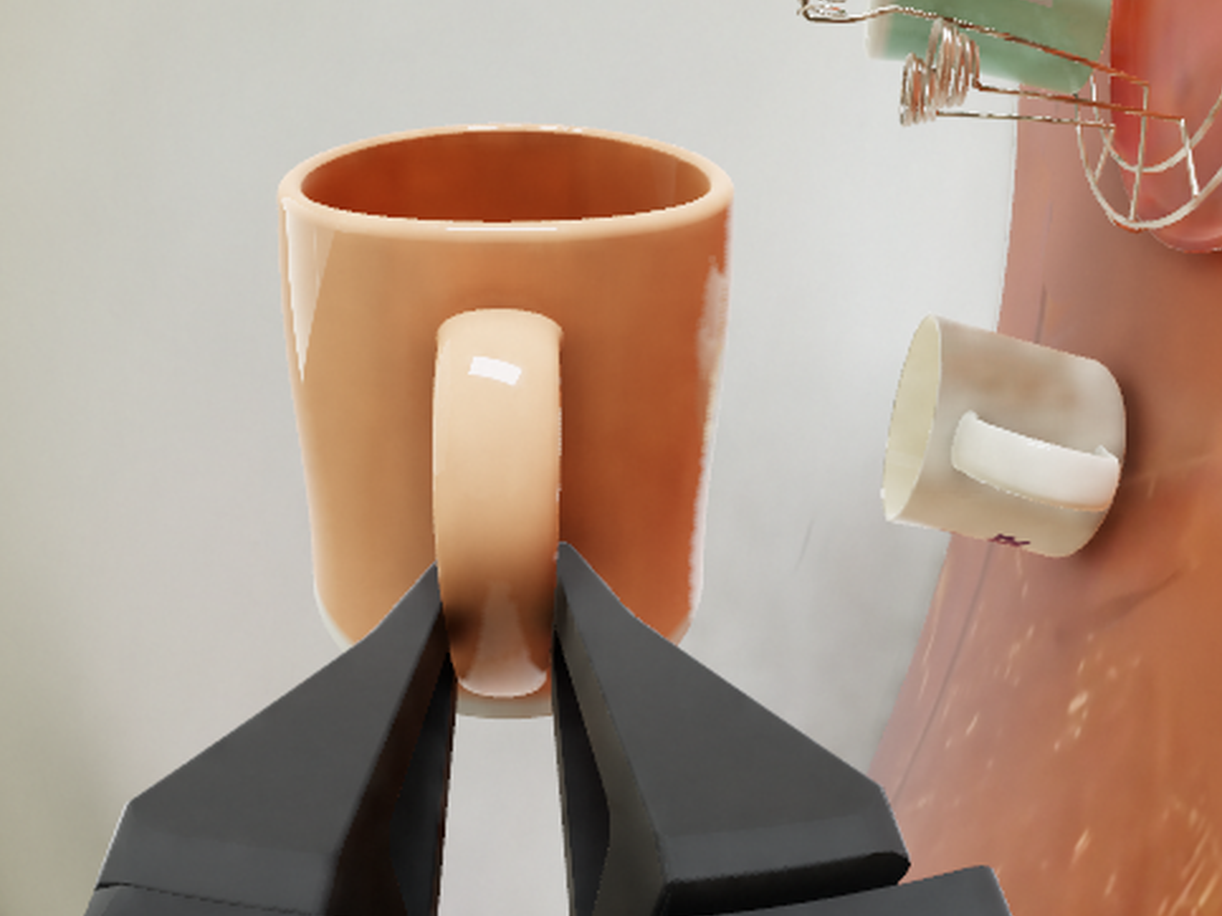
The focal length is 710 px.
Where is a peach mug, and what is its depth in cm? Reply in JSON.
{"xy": [449, 297], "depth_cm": 9.4}
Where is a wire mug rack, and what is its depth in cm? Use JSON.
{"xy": [1218, 84], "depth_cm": 13.1}
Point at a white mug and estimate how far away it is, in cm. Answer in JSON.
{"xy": [1058, 464], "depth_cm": 18.0}
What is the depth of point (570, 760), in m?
0.096
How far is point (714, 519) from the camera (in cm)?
50.3
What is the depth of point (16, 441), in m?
0.825
